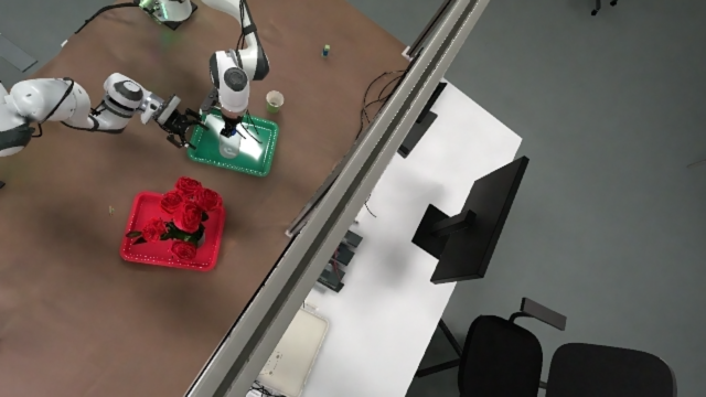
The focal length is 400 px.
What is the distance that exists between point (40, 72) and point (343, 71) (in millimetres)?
1244

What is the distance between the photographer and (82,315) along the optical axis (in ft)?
4.451

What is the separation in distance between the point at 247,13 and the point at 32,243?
1074 mm

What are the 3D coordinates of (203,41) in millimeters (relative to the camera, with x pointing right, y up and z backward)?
(-667, 701, -1768)

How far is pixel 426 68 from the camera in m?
0.545

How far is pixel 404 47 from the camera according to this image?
2126 millimetres

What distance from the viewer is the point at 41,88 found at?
3.226 ft

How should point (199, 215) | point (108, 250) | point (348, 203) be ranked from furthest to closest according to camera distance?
point (108, 250)
point (199, 215)
point (348, 203)

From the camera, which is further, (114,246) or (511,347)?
(511,347)

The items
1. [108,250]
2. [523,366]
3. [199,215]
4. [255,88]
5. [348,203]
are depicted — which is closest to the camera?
[348,203]

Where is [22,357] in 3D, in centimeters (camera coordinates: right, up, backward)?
(-106.4, -51.3, -127.7)

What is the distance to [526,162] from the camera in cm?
156.1

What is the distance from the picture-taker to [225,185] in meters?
1.629

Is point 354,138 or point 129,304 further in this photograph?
point 354,138

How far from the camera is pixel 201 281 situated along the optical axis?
1.504 m

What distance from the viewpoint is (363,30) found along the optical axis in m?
2.070

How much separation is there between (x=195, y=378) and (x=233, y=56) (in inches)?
43.81

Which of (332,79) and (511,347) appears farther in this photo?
(511,347)

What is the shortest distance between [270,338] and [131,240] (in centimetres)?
131.2

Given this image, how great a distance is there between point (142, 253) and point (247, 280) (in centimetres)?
39.3

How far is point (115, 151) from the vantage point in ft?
5.019

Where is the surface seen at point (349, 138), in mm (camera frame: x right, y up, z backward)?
(-18, 284, -1872)

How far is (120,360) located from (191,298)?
29.1cm
